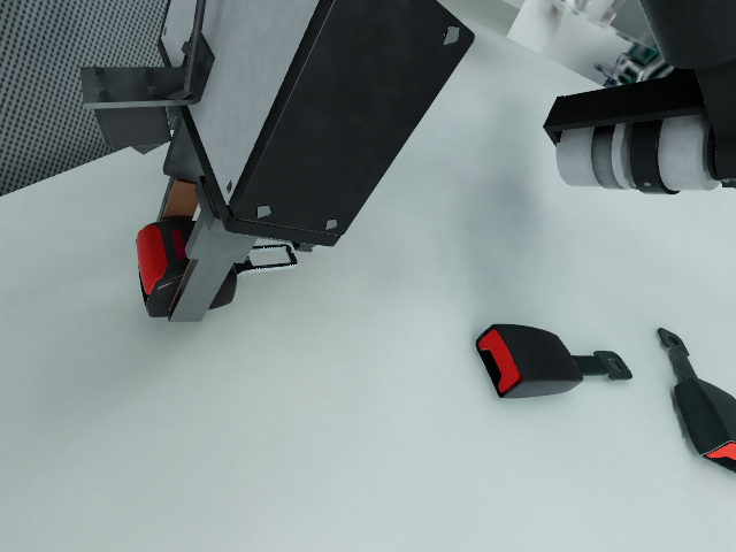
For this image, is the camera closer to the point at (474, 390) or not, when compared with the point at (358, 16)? no
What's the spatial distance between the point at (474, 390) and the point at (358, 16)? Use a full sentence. Going straight from the point at (474, 390) to the point at (358, 16) covers 254mm.
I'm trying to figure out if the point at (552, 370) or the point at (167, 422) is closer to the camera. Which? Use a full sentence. Of the point at (552, 370) and the point at (167, 422), the lower depth value goes to the point at (167, 422).
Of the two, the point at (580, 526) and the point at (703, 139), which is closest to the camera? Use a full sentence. Comparing the point at (580, 526) and the point at (703, 139), the smaller distance from the camera belongs to the point at (580, 526).
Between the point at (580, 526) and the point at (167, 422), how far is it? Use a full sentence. distance from the point at (167, 422) to the point at (580, 526) is roughly 249mm
